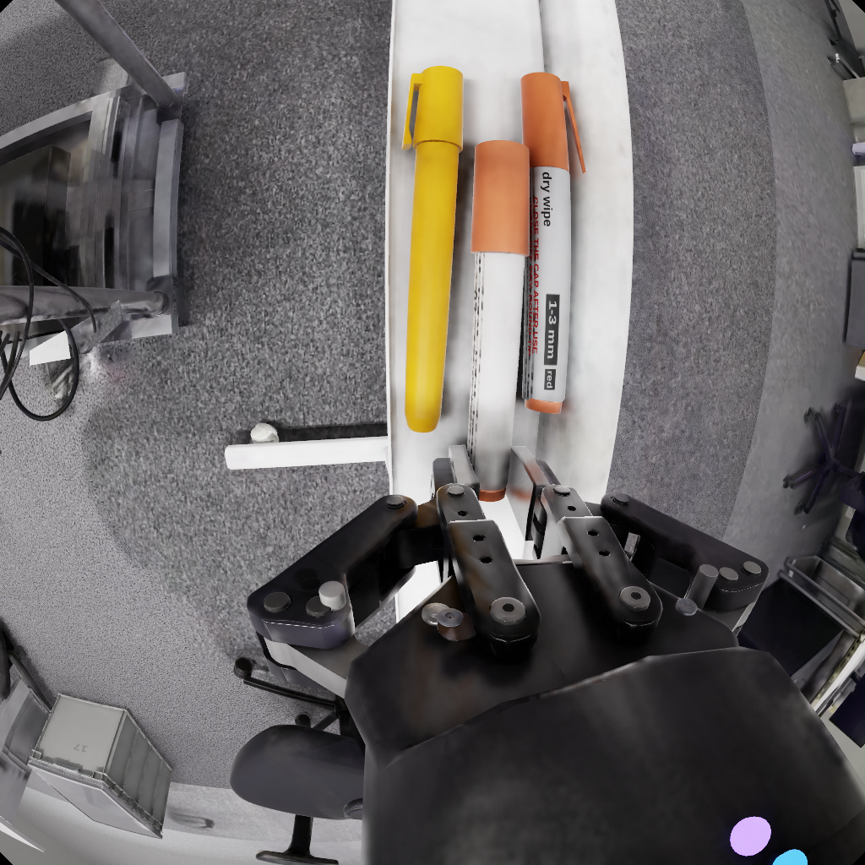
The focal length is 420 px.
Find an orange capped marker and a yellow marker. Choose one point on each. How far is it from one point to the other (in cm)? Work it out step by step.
Orange capped marker: pixel (504, 274), depth ≈ 13.2 cm
Yellow marker: pixel (437, 198), depth ≈ 12.3 cm
Difference across the image ≈ 3.3 cm
Depth difference = 13.2 - 12.3 = 0.9 cm
Total distance = √(difference across the image² + depth difference²) = √(3.3² + 0.9²) = 3.4 cm
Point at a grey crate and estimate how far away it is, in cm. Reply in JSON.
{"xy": [124, 778], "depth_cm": 90.1}
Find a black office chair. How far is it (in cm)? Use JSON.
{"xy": [314, 765], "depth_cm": 69.8}
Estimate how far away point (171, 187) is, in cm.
62.4
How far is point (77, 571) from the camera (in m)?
0.915
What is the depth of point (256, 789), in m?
0.727
